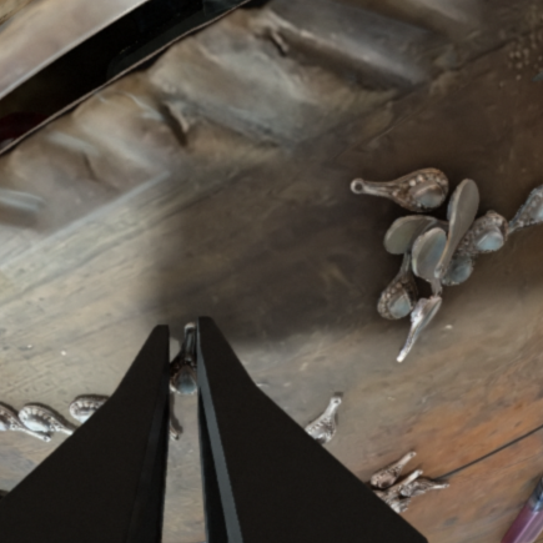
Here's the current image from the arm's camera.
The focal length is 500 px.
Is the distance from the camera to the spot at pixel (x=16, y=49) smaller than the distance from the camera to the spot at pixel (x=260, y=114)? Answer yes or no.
no
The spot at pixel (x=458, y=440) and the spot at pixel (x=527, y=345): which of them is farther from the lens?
spot at pixel (x=458, y=440)
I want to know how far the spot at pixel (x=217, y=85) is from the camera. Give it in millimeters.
93
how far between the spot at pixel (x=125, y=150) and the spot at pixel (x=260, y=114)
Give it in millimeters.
28
